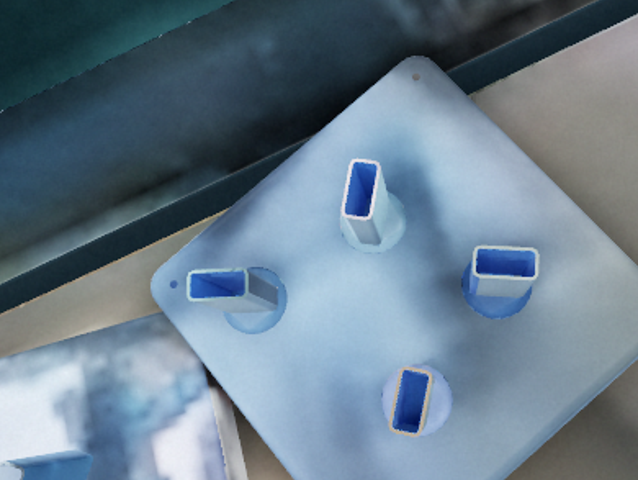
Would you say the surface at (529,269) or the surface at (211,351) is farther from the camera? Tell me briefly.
It's the surface at (211,351).
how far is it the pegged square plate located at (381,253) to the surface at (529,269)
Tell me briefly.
Looks like 53 mm.
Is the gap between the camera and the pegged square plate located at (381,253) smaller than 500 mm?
yes
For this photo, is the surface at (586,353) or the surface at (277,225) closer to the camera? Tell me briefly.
The surface at (586,353) sits closer.
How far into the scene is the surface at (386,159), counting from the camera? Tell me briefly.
Approximately 218 mm.
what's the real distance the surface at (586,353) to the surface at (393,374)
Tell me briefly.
About 64 mm.
